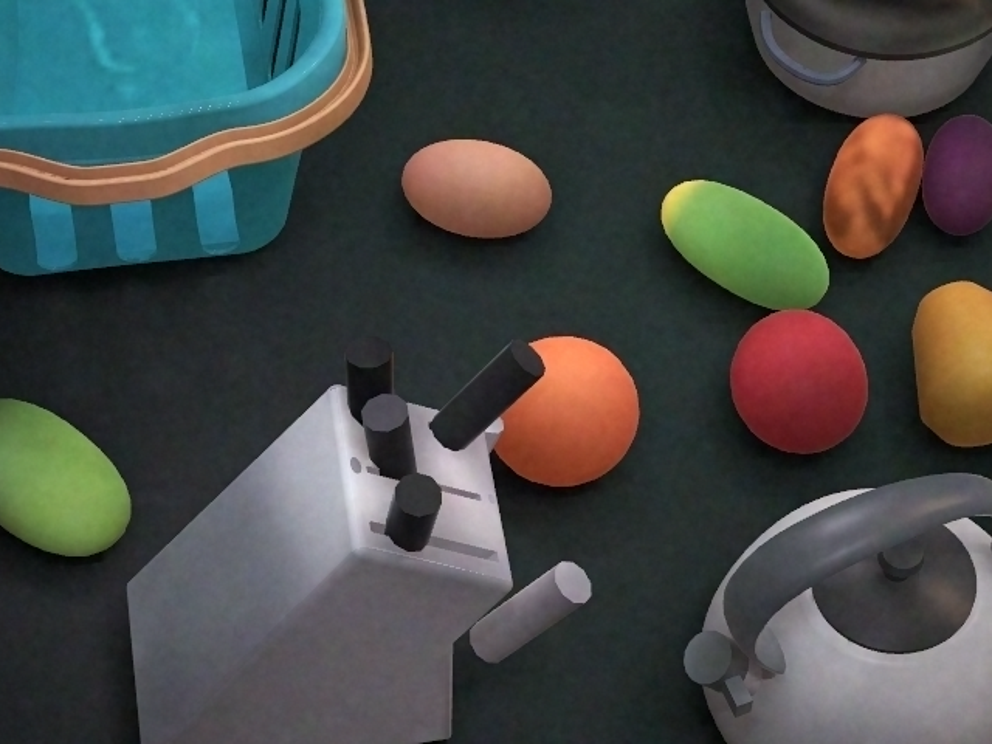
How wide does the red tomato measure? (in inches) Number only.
2.1

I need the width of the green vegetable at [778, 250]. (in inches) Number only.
1.5

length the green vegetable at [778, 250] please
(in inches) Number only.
3.0

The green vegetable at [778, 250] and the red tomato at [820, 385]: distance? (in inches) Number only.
2.9

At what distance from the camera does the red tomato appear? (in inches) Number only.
39.5

